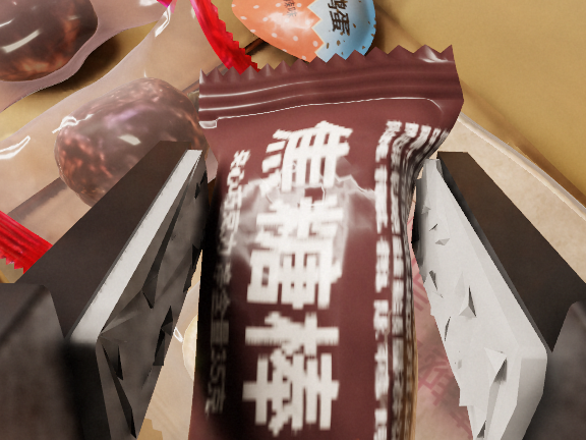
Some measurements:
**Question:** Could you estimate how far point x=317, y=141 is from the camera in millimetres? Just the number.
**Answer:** 66

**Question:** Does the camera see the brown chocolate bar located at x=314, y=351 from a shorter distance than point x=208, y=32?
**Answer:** yep

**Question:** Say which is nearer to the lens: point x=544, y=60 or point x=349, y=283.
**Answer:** point x=349, y=283

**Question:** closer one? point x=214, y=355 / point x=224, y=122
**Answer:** point x=214, y=355

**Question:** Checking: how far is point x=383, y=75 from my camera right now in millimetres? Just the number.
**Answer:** 70

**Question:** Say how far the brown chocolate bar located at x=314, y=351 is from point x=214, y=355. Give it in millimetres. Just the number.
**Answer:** 13

